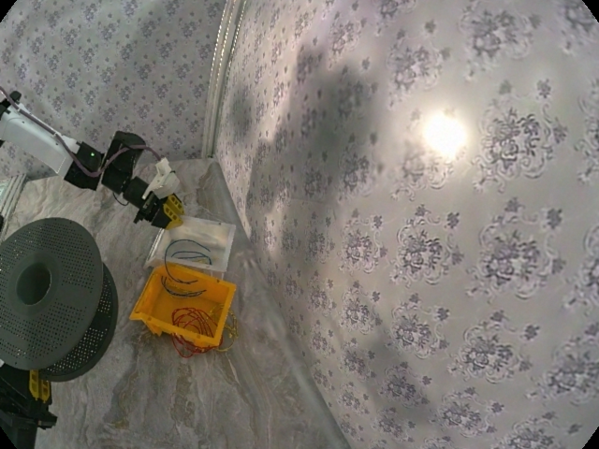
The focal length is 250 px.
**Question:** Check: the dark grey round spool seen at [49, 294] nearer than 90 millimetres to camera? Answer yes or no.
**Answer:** no

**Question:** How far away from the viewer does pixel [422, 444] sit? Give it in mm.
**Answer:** 200 millimetres

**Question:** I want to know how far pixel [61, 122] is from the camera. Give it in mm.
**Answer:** 460 millimetres

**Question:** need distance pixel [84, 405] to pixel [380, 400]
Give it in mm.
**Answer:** 495 millimetres

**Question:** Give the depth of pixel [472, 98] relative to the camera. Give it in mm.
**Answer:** 141 millimetres

